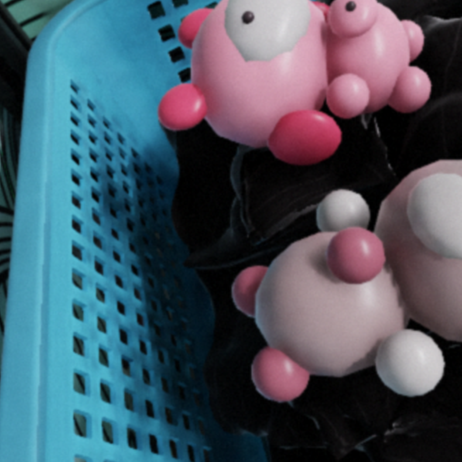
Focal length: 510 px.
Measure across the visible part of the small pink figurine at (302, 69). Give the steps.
Real size: about 8.2 cm
Opposite edges: (178, 37), (425, 101)
Size in the image = sqrt((425 - 178)^2 + (101 - 37)^2) = 255 px
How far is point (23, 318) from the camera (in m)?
0.156
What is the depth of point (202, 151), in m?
0.215
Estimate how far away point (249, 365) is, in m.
0.150
